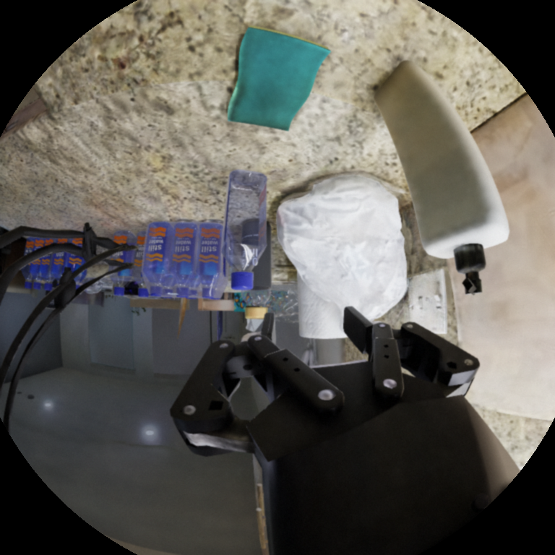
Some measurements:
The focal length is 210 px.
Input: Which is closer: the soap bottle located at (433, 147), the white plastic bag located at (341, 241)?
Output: The soap bottle.
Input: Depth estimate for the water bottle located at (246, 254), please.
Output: 281 mm.
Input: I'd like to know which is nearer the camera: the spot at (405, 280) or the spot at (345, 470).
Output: The spot at (345, 470).
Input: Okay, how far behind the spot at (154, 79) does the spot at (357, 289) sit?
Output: 227 mm.
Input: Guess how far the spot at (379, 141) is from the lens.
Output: 221 mm.
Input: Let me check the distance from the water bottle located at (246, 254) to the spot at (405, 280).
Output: 301 mm.
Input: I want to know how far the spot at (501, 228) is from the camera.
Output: 70 mm.
